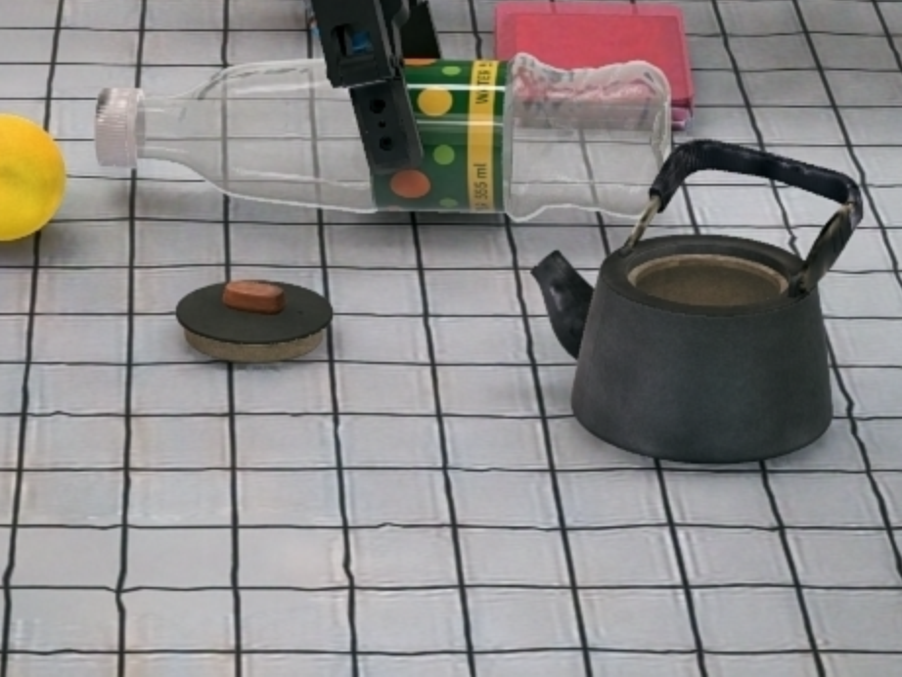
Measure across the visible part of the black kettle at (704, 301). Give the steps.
Physical span ~ 11.1 cm
Edges: (534, 277), (823, 319)
Apparent span = sqrt((823 - 534)**2 + (319 - 277)**2) = 292 px
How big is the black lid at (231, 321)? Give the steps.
Physical span ~ 5.7 cm
Edges: (178, 321), (330, 321)
Apparent span = 330 - 178 = 152 px
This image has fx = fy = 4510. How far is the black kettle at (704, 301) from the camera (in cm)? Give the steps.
Depth = focal length * physical span / apparent span = 4510 * 11.1 / 292 = 171.4 cm
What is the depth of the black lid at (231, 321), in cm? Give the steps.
Depth = focal length * physical span / apparent span = 4510 * 5.7 / 152 = 169.1 cm
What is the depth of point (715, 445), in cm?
161.8
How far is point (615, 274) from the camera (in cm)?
164.1
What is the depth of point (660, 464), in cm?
162.2
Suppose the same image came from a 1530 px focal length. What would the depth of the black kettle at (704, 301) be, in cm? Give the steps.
Depth = focal length * physical span / apparent span = 1530 * 11.1 / 292 = 58.2 cm
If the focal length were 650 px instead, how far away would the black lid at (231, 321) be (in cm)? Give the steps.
Depth = focal length * physical span / apparent span = 650 * 5.7 / 152 = 24.4 cm
